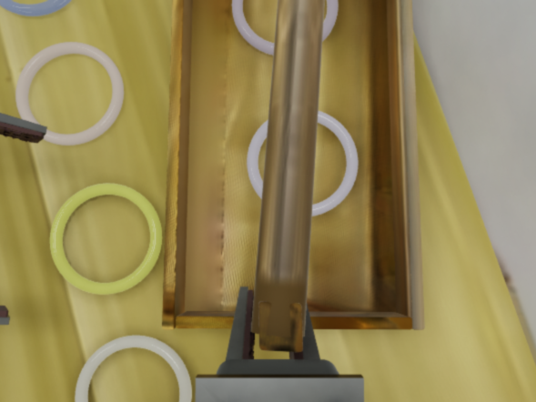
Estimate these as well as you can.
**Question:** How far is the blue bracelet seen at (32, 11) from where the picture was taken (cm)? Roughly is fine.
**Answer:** 30

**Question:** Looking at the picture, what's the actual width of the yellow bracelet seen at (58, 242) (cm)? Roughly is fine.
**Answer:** 7

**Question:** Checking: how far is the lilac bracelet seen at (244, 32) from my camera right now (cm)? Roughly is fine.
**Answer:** 29

